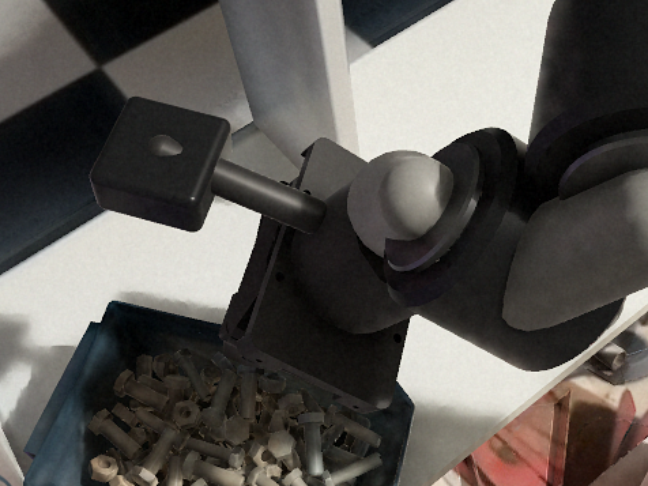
Query: If you measured straight from pixel x=613, y=41 to pixel x=281, y=76 with a ruler, what would you get?
Result: 31.9 centimetres.
Query: What distance is pixel x=281, y=76 from the camera at?
Result: 48.4 centimetres.
Query: From the camera, how far is pixel x=150, y=287?
Result: 52.8 centimetres.
Query: What distance is pixel x=59, y=372 from the camera at?
Result: 50.1 centimetres.
Query: Which one is closer to the lens, pixel x=256, y=460 or pixel x=52, y=341, in this image?
Result: Pixel x=256, y=460.
Query: Depth reading at pixel x=613, y=41?
Result: 18.3 centimetres.
